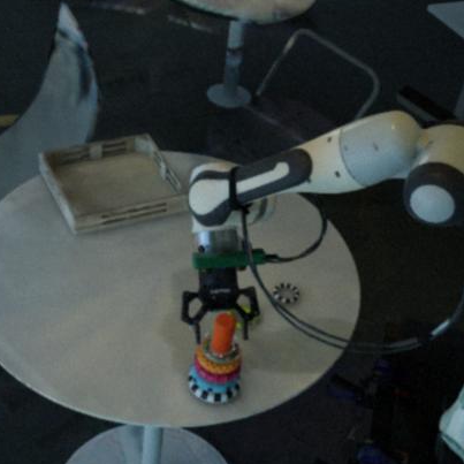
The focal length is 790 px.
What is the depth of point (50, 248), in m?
1.842
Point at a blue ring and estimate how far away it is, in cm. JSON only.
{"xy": [215, 387], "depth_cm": 154.8}
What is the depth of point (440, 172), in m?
1.179
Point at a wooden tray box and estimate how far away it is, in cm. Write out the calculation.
Location: (129, 181)
Endpoints: (53, 194), (172, 168)
Size in the image = sqrt((172 - 53)**2 + (194 - 168)**2) = 122 px
Real size ~ 31.0 cm
Distance from the camera = focal length * real size / size in the image = 790 * 31.0 / 122 = 200.7 cm
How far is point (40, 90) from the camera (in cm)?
300.7
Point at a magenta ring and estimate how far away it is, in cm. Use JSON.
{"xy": [228, 377], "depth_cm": 153.8}
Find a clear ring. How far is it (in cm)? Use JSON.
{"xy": [208, 335], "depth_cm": 153.5}
